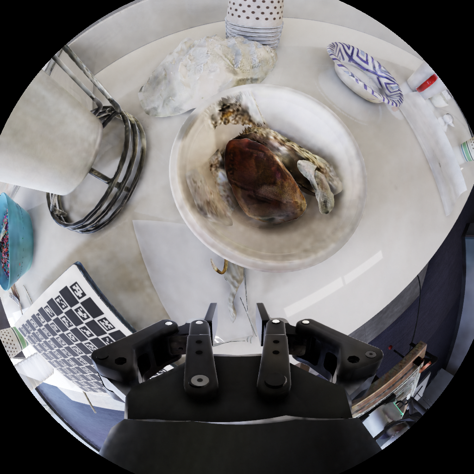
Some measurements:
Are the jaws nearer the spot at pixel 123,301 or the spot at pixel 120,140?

That would be the spot at pixel 123,301.

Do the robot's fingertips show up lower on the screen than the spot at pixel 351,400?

No.

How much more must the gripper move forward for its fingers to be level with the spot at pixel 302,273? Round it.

The spot at pixel 302,273: 0.02 metres.

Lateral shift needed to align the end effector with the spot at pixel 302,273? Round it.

0.07 metres right.

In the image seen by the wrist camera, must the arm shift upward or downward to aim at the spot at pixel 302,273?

Up, in its own frame.

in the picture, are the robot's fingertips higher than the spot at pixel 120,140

No.

